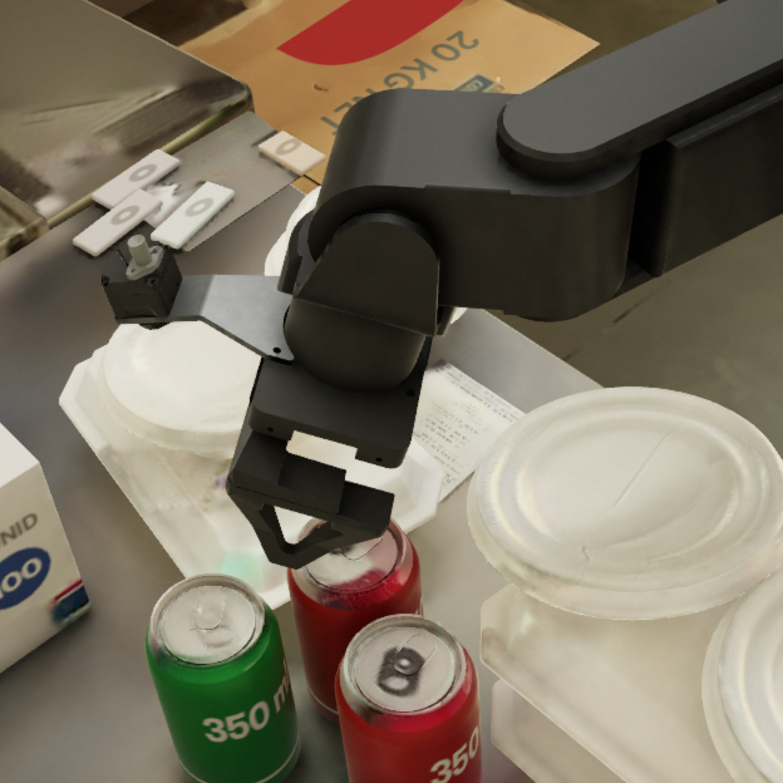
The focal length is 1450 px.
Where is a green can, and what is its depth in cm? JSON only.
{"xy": [226, 669], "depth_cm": 67.4}
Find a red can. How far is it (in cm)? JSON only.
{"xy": [393, 661], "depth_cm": 66.0}
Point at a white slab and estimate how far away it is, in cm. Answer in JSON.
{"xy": [112, 230], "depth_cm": 109.1}
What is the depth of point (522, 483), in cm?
64.1
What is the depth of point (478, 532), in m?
0.631
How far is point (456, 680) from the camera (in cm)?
65.3
